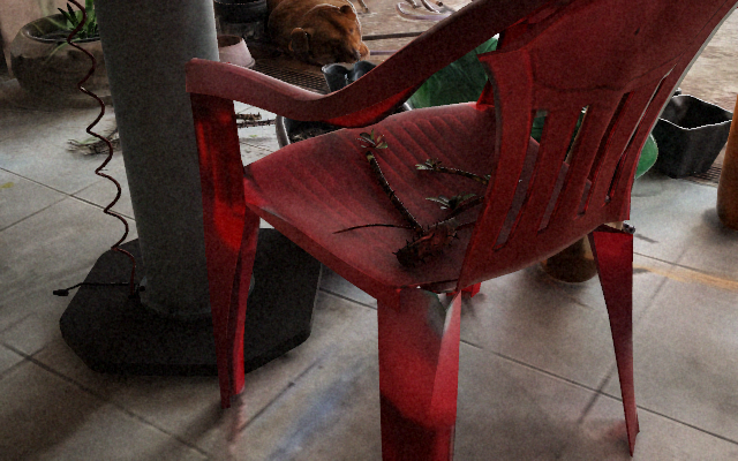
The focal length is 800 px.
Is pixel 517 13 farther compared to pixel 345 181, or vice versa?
pixel 345 181

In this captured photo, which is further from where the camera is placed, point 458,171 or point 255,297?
point 255,297

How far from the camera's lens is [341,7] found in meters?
2.618

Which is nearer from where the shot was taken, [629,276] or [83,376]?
[629,276]

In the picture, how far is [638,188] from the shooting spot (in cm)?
187.3

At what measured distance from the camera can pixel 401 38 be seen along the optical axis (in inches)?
117.20

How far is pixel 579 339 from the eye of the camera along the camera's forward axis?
1.388 metres

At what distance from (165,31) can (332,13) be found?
1505 mm

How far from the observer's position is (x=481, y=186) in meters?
1.085

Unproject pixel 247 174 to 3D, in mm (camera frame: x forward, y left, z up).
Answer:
(1047, 159, 73)

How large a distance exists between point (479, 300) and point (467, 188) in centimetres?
46.0

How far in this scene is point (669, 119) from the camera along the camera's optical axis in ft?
6.571

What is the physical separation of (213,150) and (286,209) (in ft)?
0.371

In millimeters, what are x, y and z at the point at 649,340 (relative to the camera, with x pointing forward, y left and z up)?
(1379, -485, -190)

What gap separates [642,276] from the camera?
60.85 inches

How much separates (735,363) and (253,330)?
809 mm

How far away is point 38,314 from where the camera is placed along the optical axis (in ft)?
4.930
